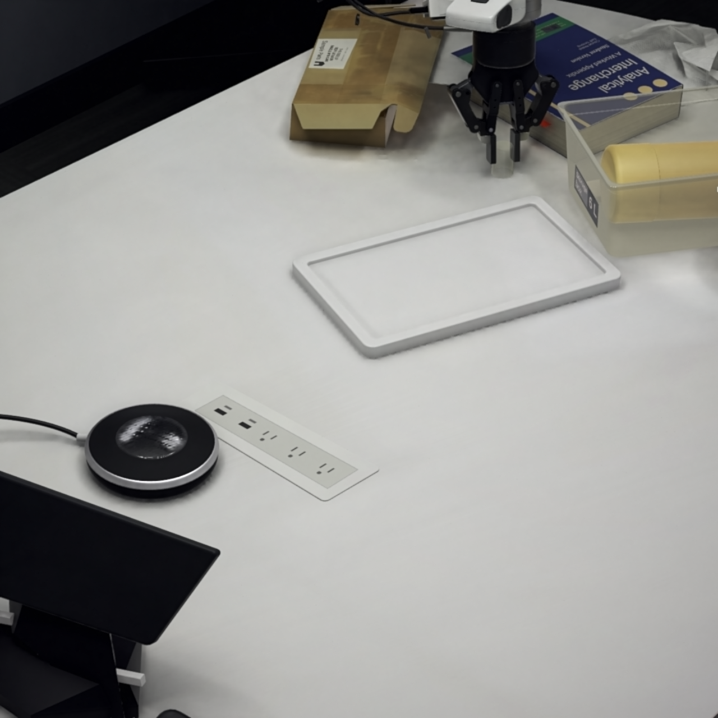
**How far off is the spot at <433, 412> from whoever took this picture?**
8.3 ft

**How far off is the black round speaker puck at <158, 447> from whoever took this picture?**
7.9 ft

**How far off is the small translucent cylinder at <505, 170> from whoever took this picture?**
9.5 ft

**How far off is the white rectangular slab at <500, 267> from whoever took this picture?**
9.0 ft

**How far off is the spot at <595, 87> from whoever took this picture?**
9.8 ft

